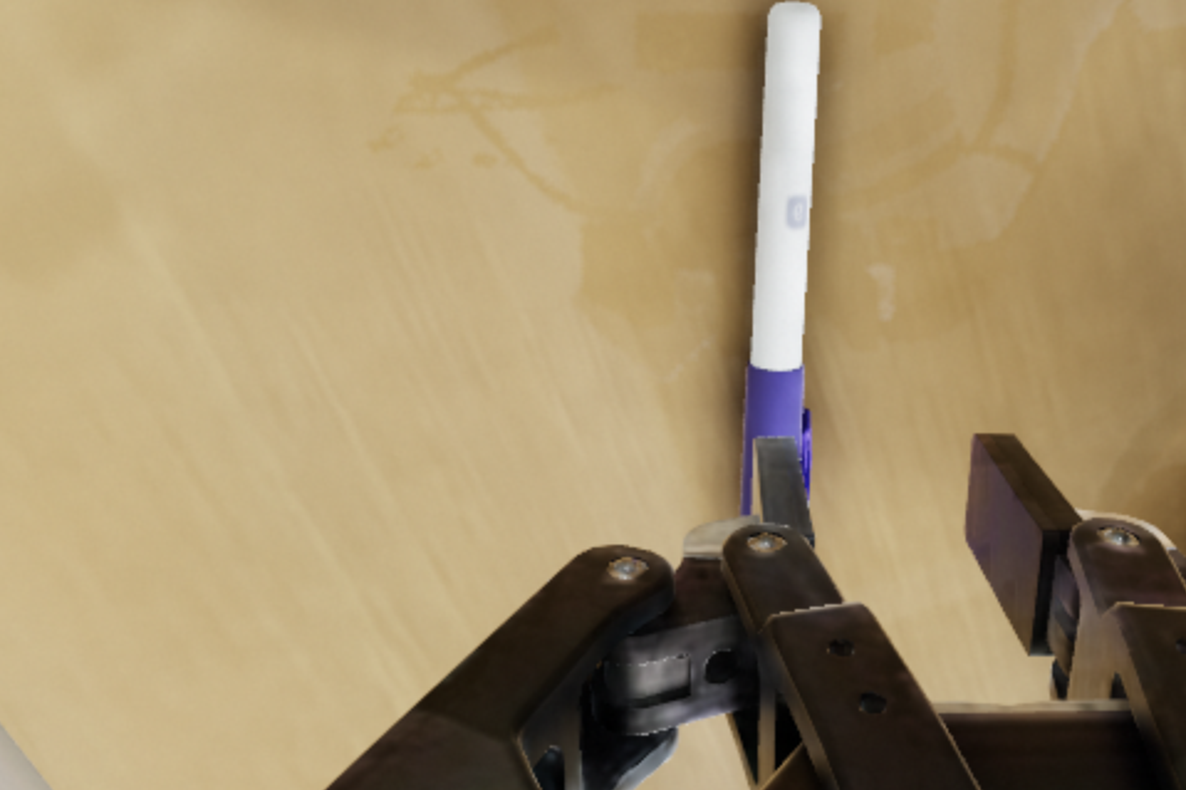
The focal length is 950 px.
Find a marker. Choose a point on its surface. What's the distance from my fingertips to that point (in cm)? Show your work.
Where the fingertips would meet: pixel (878, 483), depth ≈ 17.3 cm
Marker: pixel (776, 209), depth ≈ 19.9 cm
Ahead = object depth − fingertip depth = 19.9 − 17.3 = 2.6 cm
Right of the fingertips ≈ -1.7 cm
Down from the fingertips ≈ -5.5 cm
Total distance = √(ahead² + right² + down²) = √(2.6² + (-1.7)² + (-5.5)²) = 6.3 cm
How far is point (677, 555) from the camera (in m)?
0.239
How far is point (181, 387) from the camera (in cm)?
21.8
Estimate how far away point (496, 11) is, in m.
0.193
